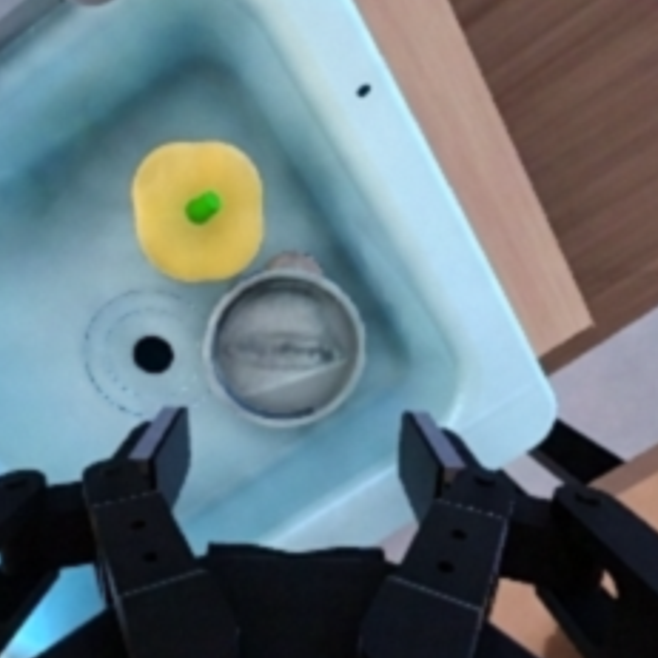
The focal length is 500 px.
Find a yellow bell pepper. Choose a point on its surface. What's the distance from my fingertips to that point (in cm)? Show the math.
Where the fingertips would meet: at (294, 439), depth ≈ 15.4 cm
Yellow bell pepper: at (197, 220), depth ≈ 15.0 cm
Ahead = object depth − fingertip depth = 15.0 − 15.4 = -0.4 cm
Right of the fingertips ≈ -2.9 cm
Down from the fingertips ≈ -6.6 cm
Straight-line distance = √(ahead² + right² + down²) = √((-0.4)² + (-2.9)² + (-6.6)²) = 7.2 cm
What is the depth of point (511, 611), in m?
0.34
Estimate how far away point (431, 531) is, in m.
0.08
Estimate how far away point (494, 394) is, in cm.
18.1
